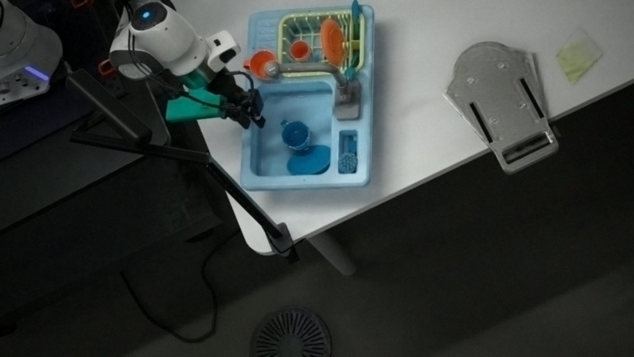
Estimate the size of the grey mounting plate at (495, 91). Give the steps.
True size ~ 28.6 cm
Edge pixels: (473, 44), (531, 164)
Size in the image = sqrt((531 - 473)**2 + (164 - 44)**2) = 133 px
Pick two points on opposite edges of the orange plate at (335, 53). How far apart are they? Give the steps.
True size ~ 9.9 cm
Edge pixels: (328, 18), (337, 66)
Size in the image = sqrt((337 - 328)**2 + (66 - 18)**2) = 49 px
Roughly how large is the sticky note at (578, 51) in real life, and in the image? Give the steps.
True size ~ 8.3 cm
Edge pixels: (562, 69), (590, 40)
Size in the image = sqrt((590 - 562)**2 + (69 - 40)**2) = 40 px
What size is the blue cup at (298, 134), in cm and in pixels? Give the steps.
True size ~ 6.1 cm
Edge pixels: (281, 134), (310, 134)
Size in the image = 310 - 281 = 29 px
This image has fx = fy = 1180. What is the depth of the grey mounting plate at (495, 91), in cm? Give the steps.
Distance = focal length * true size / size in the image = 1180 * 28.6 / 133 = 253.7 cm
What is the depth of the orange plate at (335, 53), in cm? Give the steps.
Distance = focal length * true size / size in the image = 1180 * 9.9 / 49 = 238.4 cm
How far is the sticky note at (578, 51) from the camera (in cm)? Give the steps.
Distance = focal length * true size / size in the image = 1180 * 8.3 / 40 = 244.8 cm
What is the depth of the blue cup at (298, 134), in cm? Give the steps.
Distance = focal length * true size / size in the image = 1180 * 6.1 / 29 = 248.2 cm
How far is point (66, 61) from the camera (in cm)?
252.3
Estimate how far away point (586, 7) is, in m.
2.439
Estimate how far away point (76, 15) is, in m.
2.568
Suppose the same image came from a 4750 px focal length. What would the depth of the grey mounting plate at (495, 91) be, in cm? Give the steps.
Distance = focal length * true size / size in the image = 4750 * 28.6 / 133 = 1021.4 cm
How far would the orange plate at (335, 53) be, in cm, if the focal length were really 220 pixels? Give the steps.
Distance = focal length * true size / size in the image = 220 * 9.9 / 49 = 44.4 cm
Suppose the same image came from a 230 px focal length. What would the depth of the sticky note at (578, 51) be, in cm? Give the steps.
Distance = focal length * true size / size in the image = 230 * 8.3 / 40 = 47.7 cm
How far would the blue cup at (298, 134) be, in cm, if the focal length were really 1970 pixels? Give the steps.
Distance = focal length * true size / size in the image = 1970 * 6.1 / 29 = 414.4 cm
